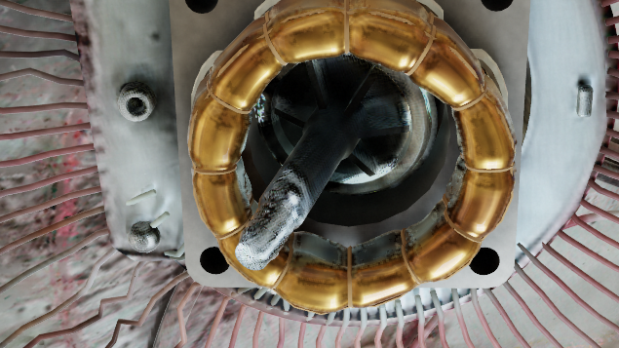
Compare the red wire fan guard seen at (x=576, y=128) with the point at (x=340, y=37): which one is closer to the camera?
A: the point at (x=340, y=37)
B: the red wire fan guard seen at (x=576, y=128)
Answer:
A
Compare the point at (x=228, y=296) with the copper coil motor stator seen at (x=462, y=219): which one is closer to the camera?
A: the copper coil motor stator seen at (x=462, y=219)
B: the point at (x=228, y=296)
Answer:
A
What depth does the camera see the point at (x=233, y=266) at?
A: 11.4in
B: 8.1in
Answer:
B
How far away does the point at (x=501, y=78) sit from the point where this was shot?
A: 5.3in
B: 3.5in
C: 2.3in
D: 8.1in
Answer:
D
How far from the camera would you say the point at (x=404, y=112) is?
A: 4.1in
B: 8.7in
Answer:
B
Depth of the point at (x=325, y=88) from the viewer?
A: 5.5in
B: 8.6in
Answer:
B
